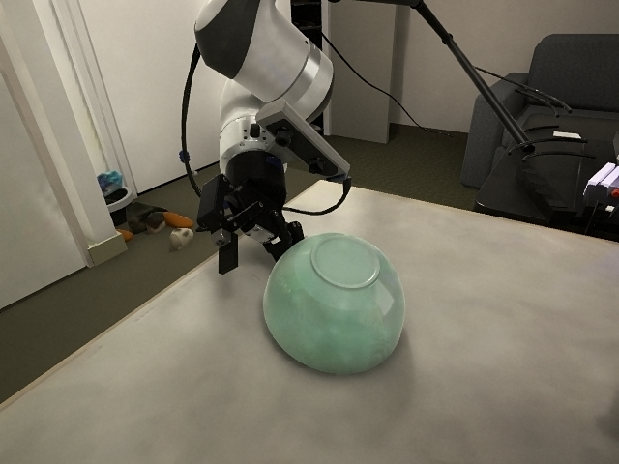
Prompt: Roughly how far is the spot at pixel (44, 167) from the mint green bowl at (353, 293) in the actual scene?
1) 492 mm
2) 1729 mm
3) 923 mm
Response: 2

Prompt: Is the mint green bowl at (353, 293) out past 600 mm from the camera?
1) No
2) Yes
Response: 1

Prompt: Which is nearer to us in this shot, the spot at pixel (391, 288) or the spot at pixel (253, 28)?
1) the spot at pixel (391, 288)
2) the spot at pixel (253, 28)
Response: 1

